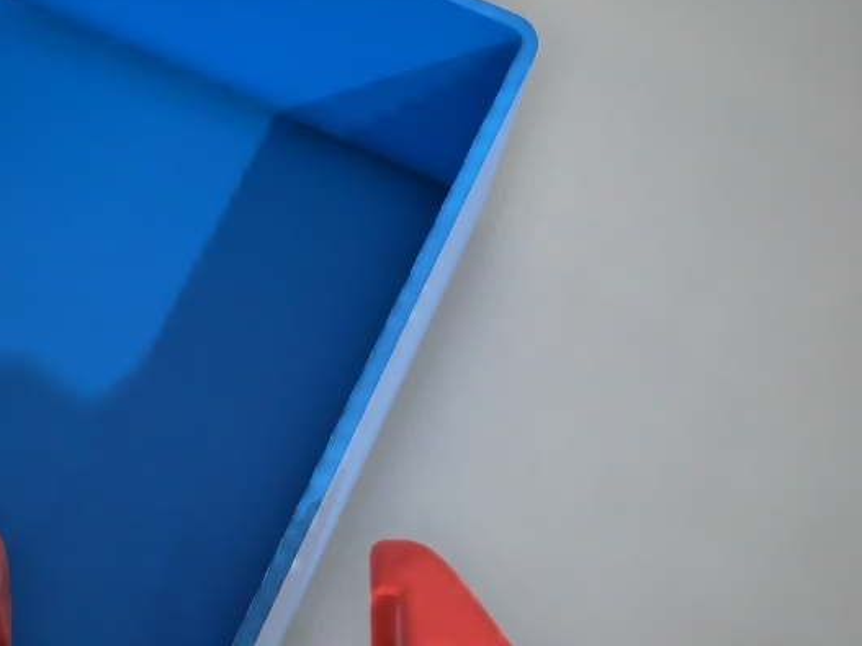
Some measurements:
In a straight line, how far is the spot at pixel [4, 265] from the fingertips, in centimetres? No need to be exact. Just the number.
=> 7
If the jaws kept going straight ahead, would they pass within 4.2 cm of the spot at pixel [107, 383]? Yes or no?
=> yes
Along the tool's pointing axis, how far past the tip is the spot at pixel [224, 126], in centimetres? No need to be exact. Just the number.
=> 8
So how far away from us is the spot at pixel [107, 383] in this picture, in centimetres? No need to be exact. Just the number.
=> 16
